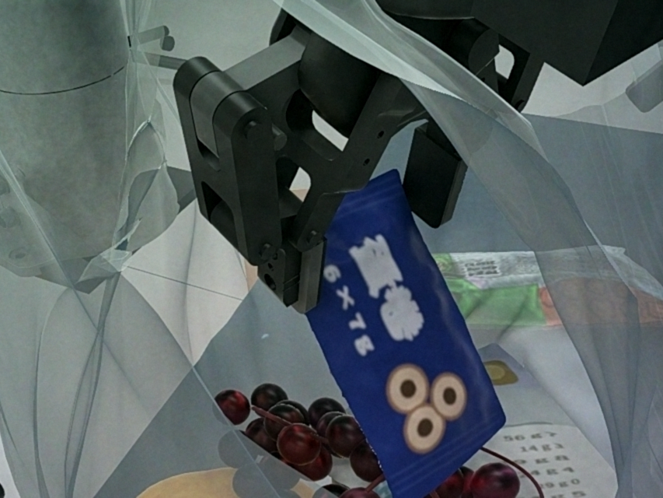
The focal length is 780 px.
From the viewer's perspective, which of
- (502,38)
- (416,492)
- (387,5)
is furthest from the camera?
(416,492)

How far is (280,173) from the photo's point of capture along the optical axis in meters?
0.237

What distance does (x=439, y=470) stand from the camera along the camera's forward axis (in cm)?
30.9

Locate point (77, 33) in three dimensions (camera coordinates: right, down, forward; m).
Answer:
(-0.176, -0.149, 0.535)

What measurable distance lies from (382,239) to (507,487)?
0.122 m

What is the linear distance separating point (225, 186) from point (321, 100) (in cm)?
3.3

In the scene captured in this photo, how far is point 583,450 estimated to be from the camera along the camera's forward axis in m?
0.373

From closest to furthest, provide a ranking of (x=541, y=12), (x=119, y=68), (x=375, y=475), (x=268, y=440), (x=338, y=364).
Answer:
(x=541, y=12), (x=338, y=364), (x=375, y=475), (x=268, y=440), (x=119, y=68)

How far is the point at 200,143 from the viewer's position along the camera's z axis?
0.200 metres

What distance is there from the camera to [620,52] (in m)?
0.129

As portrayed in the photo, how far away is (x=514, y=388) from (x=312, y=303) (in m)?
0.182

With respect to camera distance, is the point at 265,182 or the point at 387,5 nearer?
the point at 387,5

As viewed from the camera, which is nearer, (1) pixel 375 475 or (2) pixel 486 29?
(2) pixel 486 29

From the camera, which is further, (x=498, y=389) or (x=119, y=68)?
(x=119, y=68)

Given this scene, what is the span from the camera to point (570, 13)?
0.122 metres

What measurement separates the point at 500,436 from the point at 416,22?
9.17 inches

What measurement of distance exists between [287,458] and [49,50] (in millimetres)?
339

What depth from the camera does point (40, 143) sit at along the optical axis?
57.2cm

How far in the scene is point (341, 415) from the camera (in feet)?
1.217

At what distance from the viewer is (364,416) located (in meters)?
0.290

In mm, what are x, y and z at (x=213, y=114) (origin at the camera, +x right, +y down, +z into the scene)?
(-28, -32, 182)

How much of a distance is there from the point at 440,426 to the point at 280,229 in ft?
0.403

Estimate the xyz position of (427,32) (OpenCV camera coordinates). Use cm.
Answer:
(2.6, -5.8, 20.9)
